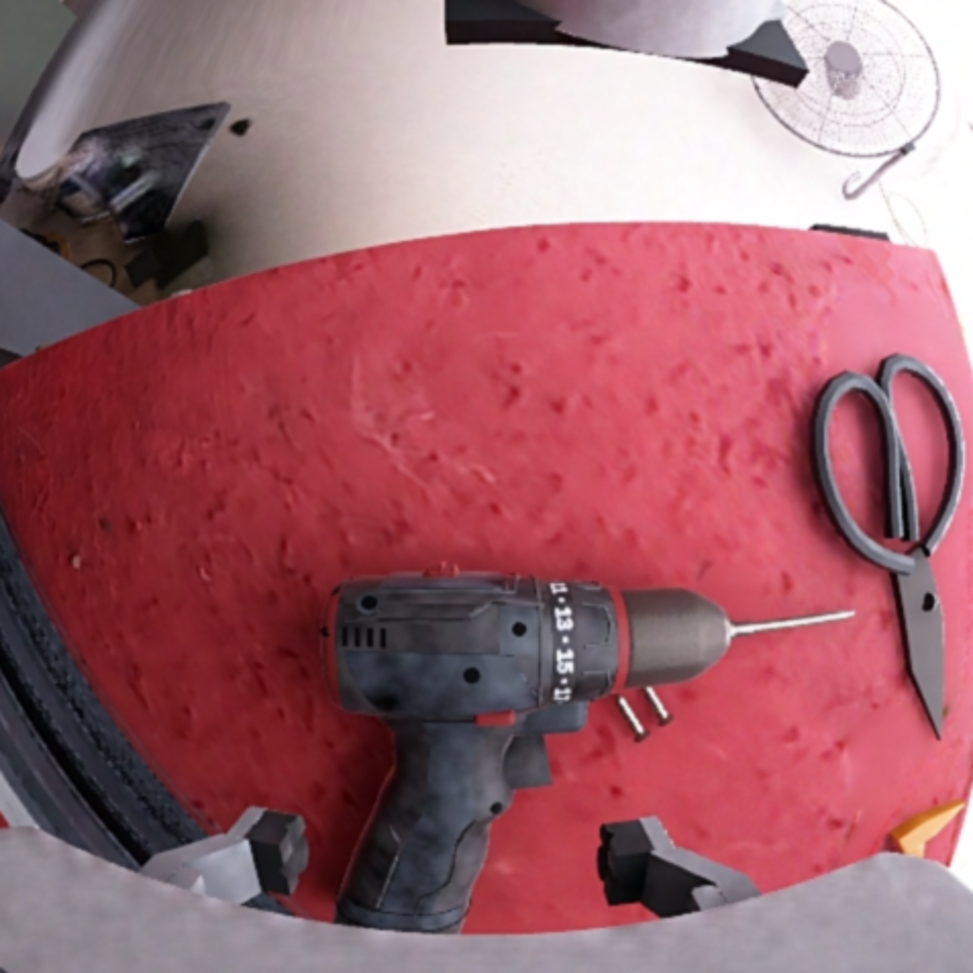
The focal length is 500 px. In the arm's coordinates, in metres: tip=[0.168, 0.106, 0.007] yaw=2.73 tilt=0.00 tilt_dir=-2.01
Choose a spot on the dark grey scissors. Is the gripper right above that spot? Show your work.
Dark grey scissors: pixel (927, 678)
Going straight down, the gripper lands at: (457, 772)
Gap right in the image ≈ 0.250 m
Gap up in the image ≈ -0.007 m (measured in the arm's xy plane; from this camera angle, the point appears above the landing spot)
Image right, in the arm's axes = (cos(yaw), sin(yaw)) = (cos(2.73), sin(2.73)) = (-0.916, 0.400)
Image up, in the arm's axes = (-sin(yaw), cos(yaw)) = (-0.400, -0.916)
Move = gap right × image right + gap up × image up = 0.250 × (-0.916, 0.400) + (-0.007) × (-0.400, -0.916) = (-0.226, 0.106) m
Goal = tip + move = (0.168, 0.106) + (-0.226, 0.106) = (-0.058, 0.212) m
Distance to move = √((-0.226)² + 0.106²) = 0.250 m
Lined up (within 0.02 m)? 0.250 ≥ 0.02, so no
